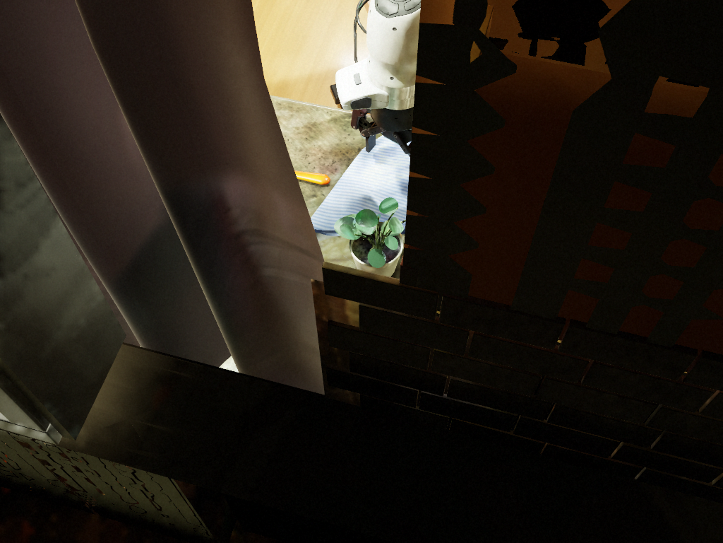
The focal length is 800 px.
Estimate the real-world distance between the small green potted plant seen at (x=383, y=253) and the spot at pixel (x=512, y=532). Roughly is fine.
0.49 m
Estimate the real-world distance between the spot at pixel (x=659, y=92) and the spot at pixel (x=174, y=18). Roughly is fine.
0.48 m
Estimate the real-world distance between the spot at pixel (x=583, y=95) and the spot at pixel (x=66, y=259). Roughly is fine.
0.51 m
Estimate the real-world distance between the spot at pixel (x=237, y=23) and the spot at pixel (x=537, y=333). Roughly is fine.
0.33 m
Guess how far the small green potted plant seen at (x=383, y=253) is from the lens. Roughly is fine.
1.18 m
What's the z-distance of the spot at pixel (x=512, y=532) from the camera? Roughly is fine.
0.81 m
